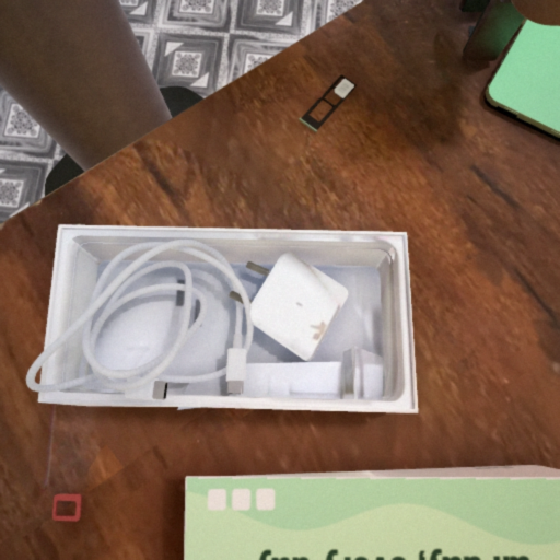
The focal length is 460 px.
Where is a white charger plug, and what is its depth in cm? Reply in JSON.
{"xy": [289, 303], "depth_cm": 25.0}
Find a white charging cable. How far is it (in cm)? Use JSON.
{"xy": [234, 369], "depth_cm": 24.1}
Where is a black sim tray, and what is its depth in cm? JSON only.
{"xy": [308, 120], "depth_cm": 31.0}
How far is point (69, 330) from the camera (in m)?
0.201
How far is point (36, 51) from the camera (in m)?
0.469
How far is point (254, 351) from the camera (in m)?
0.267
